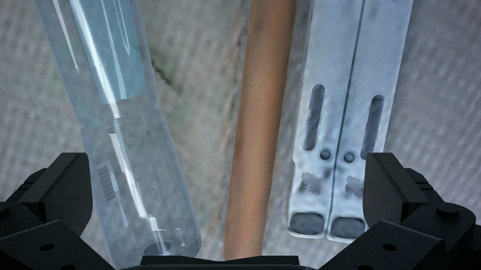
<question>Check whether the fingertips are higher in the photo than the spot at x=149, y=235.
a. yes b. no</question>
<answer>a</answer>
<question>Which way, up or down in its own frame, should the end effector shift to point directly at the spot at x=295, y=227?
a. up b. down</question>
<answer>b</answer>
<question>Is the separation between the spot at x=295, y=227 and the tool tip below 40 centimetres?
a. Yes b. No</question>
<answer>a</answer>
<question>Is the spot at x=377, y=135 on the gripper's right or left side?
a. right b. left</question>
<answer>a</answer>
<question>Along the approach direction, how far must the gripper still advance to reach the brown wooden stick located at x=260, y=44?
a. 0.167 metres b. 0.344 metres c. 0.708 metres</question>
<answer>a</answer>
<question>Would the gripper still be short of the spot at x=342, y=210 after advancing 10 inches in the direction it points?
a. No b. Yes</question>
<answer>a</answer>
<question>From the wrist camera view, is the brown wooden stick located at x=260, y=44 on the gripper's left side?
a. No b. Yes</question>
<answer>a</answer>
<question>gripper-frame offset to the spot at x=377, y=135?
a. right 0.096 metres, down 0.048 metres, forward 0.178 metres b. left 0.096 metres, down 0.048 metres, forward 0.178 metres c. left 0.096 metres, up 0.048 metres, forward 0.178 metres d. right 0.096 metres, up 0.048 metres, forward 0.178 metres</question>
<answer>a</answer>
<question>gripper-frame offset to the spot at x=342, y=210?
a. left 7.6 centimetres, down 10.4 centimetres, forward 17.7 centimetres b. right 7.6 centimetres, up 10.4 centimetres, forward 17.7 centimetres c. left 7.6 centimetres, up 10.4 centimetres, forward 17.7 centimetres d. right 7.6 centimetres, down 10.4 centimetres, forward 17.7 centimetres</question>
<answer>d</answer>
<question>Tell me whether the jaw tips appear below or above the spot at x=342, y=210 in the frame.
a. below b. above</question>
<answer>b</answer>
